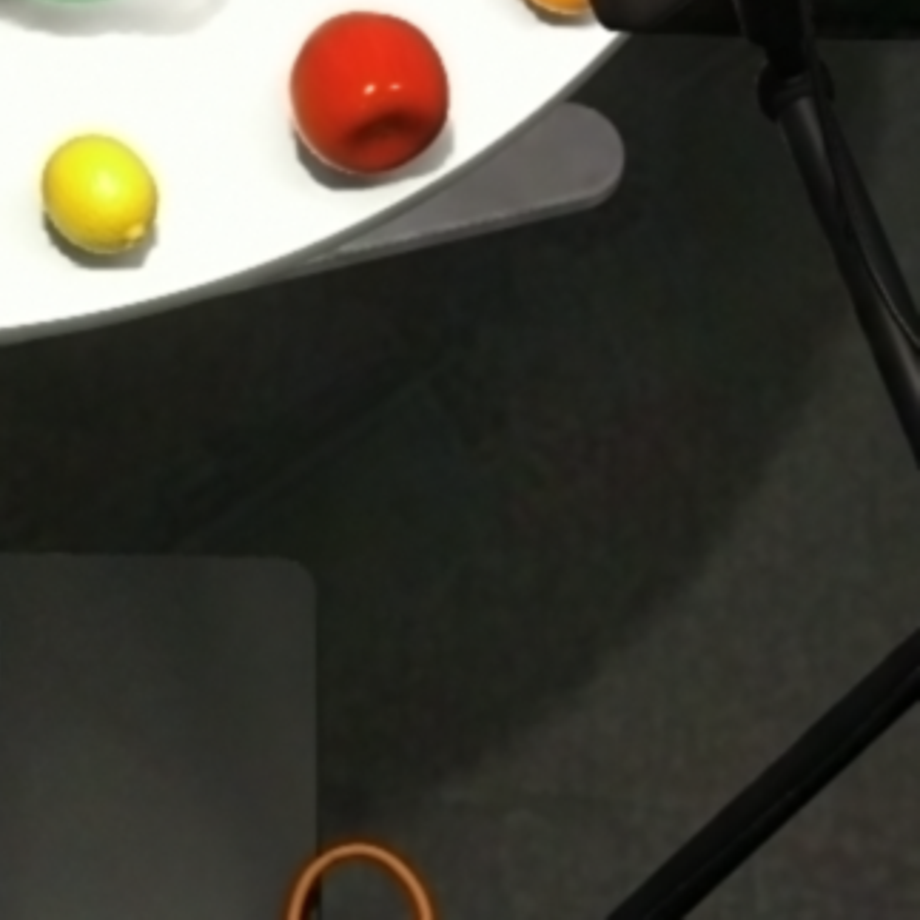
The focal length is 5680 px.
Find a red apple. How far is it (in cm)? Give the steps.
Location: (354, 64)
Endpoints: (287, 92), (450, 92)
Span in pixels = 450 − 287 = 163 px
True span ≈ 8.0 cm
Depth = focal length × true span ÷ span in pixels = 5680 × 8.0 ÷ 163 = 278.8 cm
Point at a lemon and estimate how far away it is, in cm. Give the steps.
Location: (78, 183)
Endpoints: (72, 139), (126, 247)
Span in pixels = √((126 − 72)² + (247 − 139)²) = 121 px
True span ≈ 5.9 cm
Depth = focal length × true span ÷ span in pixels = 5680 × 5.9 ÷ 121 = 277.0 cm
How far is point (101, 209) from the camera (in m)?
2.757
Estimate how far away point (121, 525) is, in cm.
357.8
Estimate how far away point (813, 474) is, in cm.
360.0
